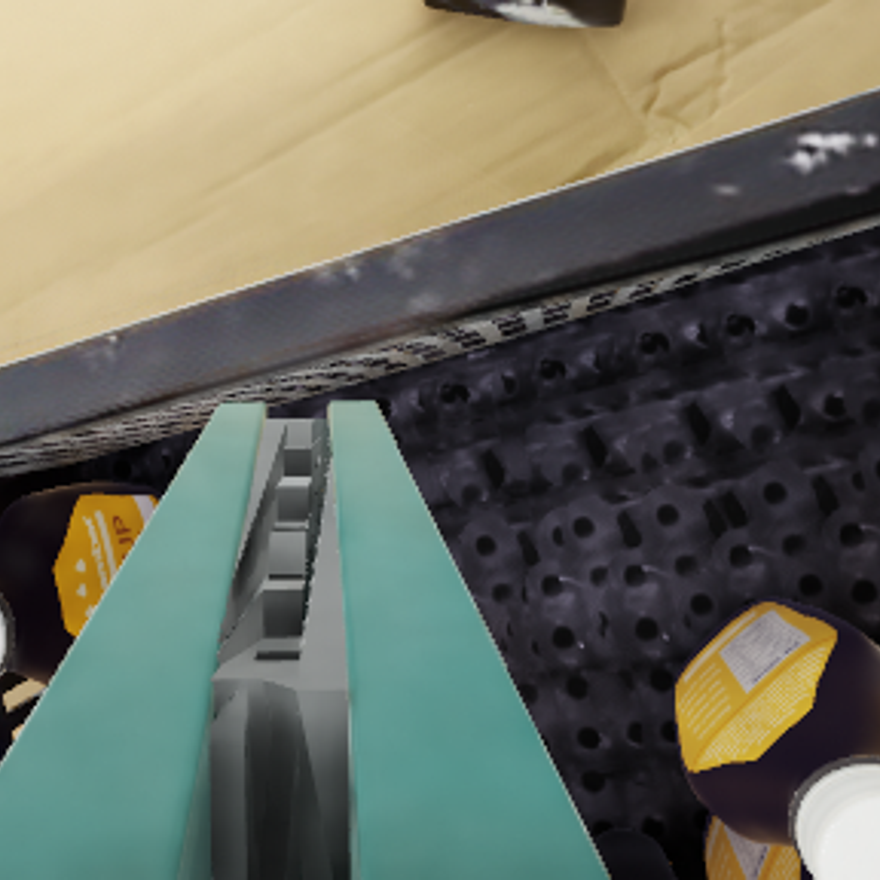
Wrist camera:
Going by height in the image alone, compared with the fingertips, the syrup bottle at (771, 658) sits lower.
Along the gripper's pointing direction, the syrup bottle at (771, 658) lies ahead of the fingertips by 19.7 centimetres.
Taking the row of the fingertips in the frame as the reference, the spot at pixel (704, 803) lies below it.
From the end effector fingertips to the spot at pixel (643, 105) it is 38.2 centimetres.
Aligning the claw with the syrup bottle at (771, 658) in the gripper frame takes 15.9 centimetres to the right and 13.3 centimetres down.
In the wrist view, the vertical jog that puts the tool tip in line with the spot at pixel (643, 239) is 1.8 centimetres up.
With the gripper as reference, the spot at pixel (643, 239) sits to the right.
